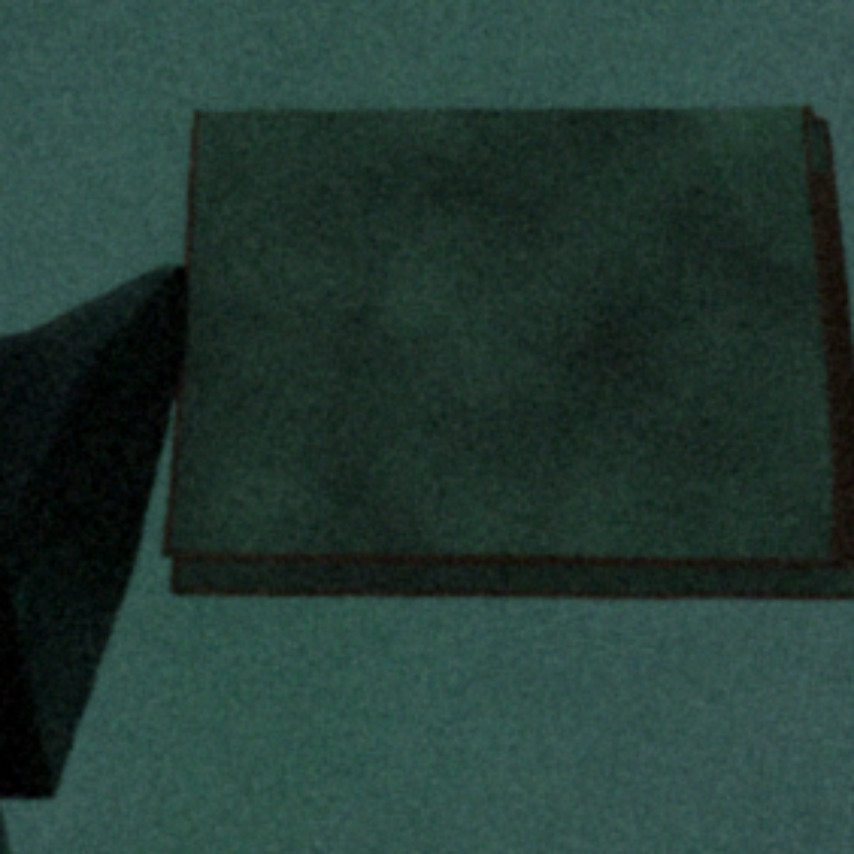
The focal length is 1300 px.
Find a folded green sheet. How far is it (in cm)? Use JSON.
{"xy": [507, 274], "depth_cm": 13.1}
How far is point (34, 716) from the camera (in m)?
0.082
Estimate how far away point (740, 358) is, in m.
0.127
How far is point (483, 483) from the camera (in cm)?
12.4
